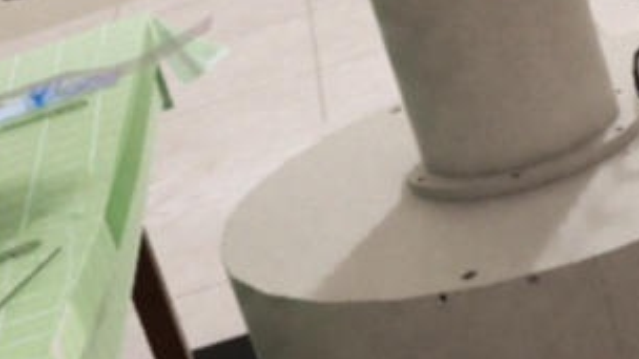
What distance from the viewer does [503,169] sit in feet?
4.725

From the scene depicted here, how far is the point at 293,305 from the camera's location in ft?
4.524

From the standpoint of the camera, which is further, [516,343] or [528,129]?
[528,129]

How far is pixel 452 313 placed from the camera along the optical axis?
51.22 inches

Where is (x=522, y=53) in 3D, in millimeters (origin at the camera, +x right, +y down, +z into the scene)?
(148, -92, 1411)

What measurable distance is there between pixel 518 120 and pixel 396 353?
21.1cm

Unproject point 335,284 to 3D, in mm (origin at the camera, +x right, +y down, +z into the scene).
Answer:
(11, 75, 1373)

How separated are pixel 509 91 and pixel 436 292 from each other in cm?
19.5

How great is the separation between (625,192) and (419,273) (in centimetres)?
15.8

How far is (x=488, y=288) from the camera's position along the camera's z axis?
4.216 feet

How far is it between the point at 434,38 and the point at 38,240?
0.325 m

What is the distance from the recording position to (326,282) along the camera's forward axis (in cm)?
138.2

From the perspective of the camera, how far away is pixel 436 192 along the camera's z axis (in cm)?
146.1

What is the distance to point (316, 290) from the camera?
137.3cm

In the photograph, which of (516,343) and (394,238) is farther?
(394,238)

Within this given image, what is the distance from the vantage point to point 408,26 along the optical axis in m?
1.425

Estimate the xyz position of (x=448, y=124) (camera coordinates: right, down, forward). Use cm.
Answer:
(9.7, -4.1, 144.4)

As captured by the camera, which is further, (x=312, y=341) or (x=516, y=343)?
(x=312, y=341)

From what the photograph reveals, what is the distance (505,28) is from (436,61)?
2.29 inches

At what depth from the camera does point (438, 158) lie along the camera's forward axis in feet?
4.823

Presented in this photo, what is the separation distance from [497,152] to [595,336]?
0.199 meters
